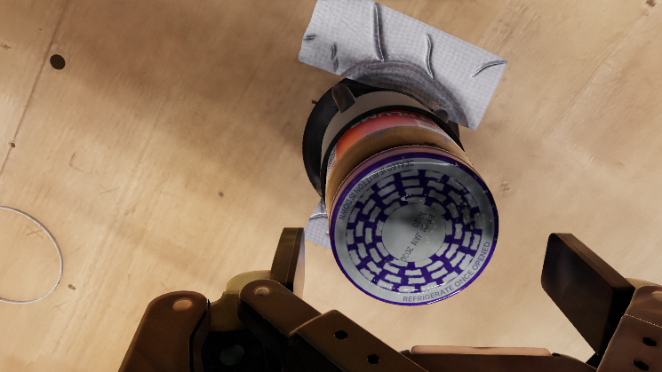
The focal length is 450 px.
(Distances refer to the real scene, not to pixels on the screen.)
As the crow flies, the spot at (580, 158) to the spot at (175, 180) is 27.8 centimetres.
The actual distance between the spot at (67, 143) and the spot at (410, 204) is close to 25.3 centimetres.
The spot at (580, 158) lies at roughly 30.2 centimetres from the camera.
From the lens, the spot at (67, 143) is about 30.5 centimetres away.
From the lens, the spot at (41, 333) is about 35.6 centimetres away.
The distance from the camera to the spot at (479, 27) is 27.6 centimetres.
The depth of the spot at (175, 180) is 31.2 centimetres.
